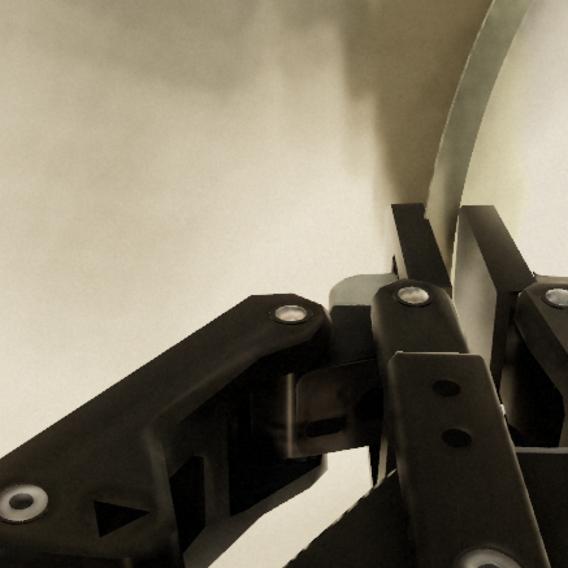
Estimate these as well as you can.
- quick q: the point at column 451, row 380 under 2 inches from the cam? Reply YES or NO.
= NO.
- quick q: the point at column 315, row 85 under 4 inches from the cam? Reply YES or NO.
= NO.
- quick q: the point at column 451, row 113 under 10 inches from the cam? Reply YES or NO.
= YES.
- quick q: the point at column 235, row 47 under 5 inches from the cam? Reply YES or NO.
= NO.
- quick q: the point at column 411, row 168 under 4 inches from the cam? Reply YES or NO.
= NO.
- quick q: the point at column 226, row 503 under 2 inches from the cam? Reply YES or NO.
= NO.
